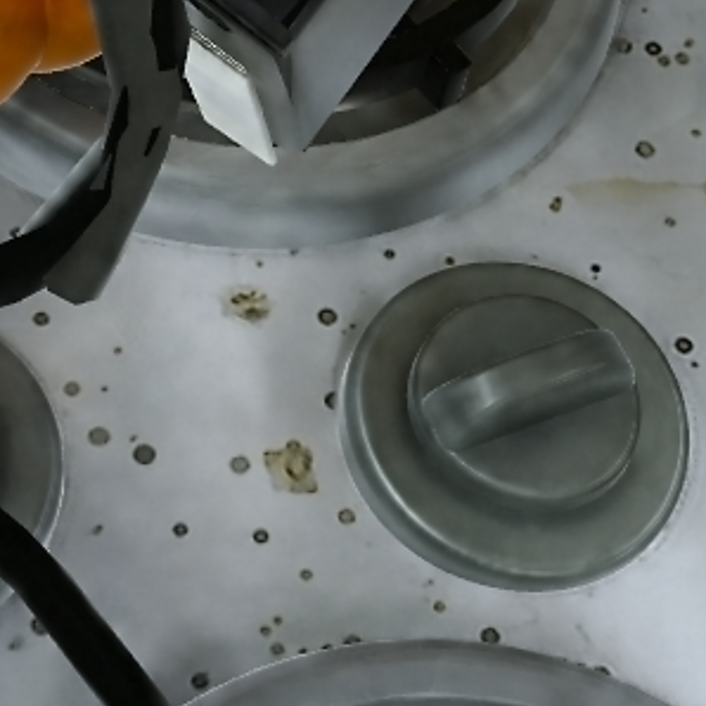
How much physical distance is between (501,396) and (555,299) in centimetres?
3.3

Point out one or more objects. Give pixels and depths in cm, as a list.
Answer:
- hob knob [501, 422]: 32.4 cm

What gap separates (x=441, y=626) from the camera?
1.069ft

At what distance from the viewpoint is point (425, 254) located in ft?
1.162

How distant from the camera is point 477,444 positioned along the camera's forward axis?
327 millimetres

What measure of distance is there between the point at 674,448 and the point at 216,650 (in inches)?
2.98

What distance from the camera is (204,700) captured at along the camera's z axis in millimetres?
304

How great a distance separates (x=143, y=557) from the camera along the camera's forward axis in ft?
1.062

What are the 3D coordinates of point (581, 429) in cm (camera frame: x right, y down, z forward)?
(3.4, 1.1, 33.2)

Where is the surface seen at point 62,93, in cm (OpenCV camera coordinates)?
(-4.4, -4.0, 34.4)

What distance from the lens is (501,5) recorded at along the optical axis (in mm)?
358

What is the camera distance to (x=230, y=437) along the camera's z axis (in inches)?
13.17

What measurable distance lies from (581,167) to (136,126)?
0.216 meters

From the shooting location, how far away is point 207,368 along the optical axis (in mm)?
339
